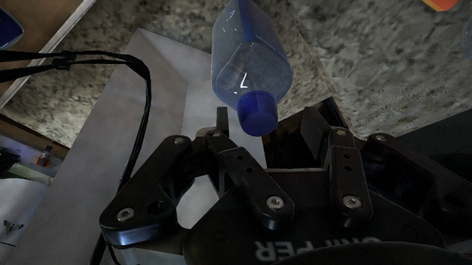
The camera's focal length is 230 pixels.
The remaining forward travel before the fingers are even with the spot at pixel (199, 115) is 5.7 centimeters.
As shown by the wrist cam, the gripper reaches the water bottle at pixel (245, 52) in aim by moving up.
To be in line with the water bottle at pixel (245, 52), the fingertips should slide 1.2 centimeters left.
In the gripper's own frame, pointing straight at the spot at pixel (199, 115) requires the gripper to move down.
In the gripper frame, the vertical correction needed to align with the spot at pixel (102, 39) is 3.1 centimeters up.
